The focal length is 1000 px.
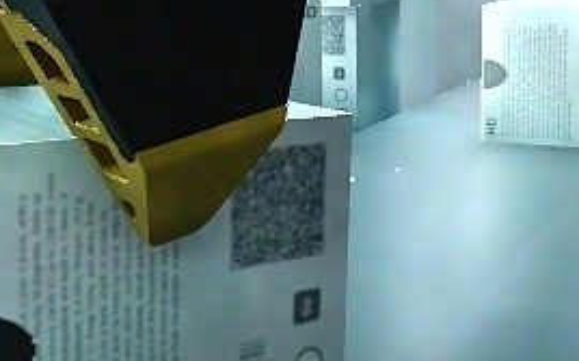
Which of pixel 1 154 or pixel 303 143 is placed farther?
pixel 303 143

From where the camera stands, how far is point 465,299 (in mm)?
373

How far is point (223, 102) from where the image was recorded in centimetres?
19.1

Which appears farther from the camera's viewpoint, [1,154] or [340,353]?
[340,353]

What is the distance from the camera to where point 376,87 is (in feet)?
2.362

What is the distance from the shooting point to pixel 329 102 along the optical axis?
2.282 ft

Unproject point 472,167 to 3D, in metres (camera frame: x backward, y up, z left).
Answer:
(-0.585, 0.008, -0.102)

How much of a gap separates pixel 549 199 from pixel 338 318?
0.931 feet

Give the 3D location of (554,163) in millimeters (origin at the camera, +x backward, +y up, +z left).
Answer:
(-594, 11, -148)

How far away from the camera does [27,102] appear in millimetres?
248

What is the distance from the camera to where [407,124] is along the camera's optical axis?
0.725 metres

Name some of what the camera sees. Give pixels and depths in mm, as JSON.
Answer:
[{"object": "white box", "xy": [223, 331], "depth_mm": 232}]

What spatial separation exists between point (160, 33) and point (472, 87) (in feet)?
2.441

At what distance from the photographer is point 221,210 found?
225mm

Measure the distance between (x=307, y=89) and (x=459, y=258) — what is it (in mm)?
166

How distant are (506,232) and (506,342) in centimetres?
12.8

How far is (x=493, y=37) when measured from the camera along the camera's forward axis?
643mm
